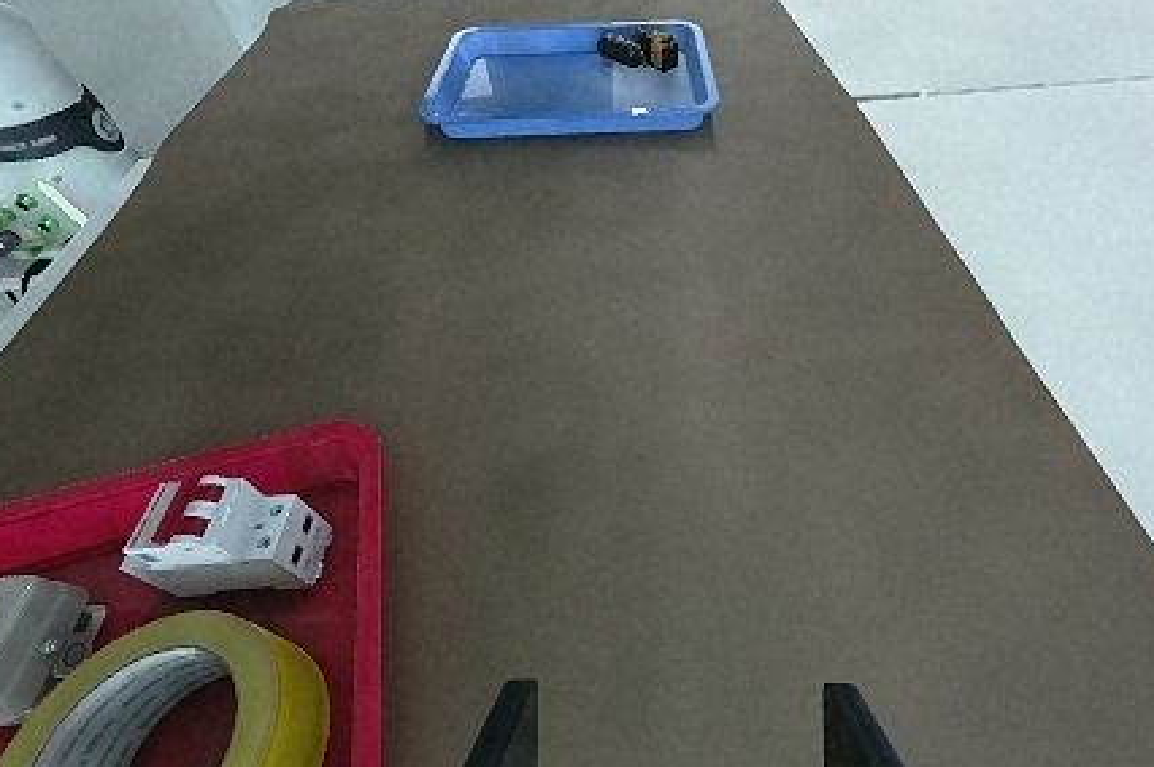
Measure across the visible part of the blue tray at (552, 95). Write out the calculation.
Physical size ≈ 33.2 cm
Edge pixels: (429, 83), (713, 73)
Size in the image = √((713 - 429)² + (83 - 73)²) = 284 px
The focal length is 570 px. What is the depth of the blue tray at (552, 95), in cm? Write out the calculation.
Depth = focal length × physical size / size in the image = 570 × 33.2 / 284 = 66.6 cm
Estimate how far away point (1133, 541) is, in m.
0.339
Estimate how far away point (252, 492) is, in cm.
30.6
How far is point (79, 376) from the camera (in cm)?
43.6
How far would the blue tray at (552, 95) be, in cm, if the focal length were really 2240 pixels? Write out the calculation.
Depth = focal length × physical size / size in the image = 2240 × 33.2 / 284 = 261.9 cm
